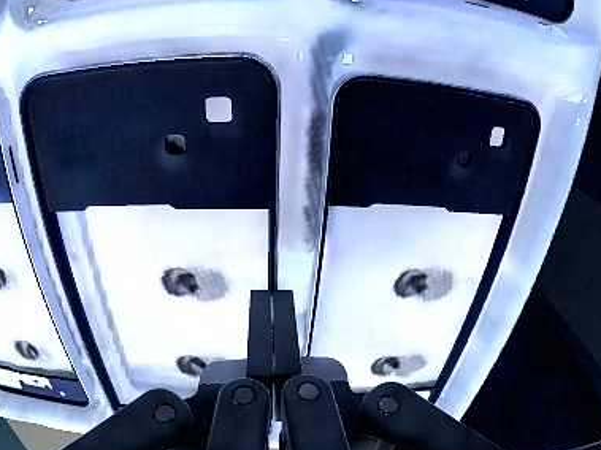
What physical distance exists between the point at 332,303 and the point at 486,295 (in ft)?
0.21

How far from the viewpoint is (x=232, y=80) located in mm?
91

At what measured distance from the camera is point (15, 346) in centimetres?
15.2

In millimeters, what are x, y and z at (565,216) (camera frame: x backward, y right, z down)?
(-337, 282, -12)

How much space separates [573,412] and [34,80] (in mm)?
747

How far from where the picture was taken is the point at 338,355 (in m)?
0.17

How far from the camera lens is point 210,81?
0.296ft

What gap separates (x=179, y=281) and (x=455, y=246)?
0.11 m

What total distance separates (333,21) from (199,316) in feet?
0.39

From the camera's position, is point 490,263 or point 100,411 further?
point 100,411

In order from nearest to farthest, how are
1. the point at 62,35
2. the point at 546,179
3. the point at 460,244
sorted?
the point at 62,35 < the point at 546,179 < the point at 460,244

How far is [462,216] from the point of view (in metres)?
0.14

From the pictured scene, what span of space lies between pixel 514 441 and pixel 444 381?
434 mm

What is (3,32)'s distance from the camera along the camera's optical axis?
0.271 feet

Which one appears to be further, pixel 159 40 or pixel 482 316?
pixel 482 316

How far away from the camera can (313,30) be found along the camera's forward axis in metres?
0.10

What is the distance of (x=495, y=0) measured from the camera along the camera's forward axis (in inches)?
3.57

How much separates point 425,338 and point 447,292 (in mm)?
27

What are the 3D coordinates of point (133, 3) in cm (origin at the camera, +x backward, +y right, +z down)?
(-9.2, -4.7, -6.6)

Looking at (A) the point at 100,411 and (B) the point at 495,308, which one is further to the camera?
(A) the point at 100,411

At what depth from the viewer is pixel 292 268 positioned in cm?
13.7

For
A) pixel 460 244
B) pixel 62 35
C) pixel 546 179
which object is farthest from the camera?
pixel 460 244

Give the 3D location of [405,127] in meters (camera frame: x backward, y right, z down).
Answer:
(-0.112, 0.032, -0.030)
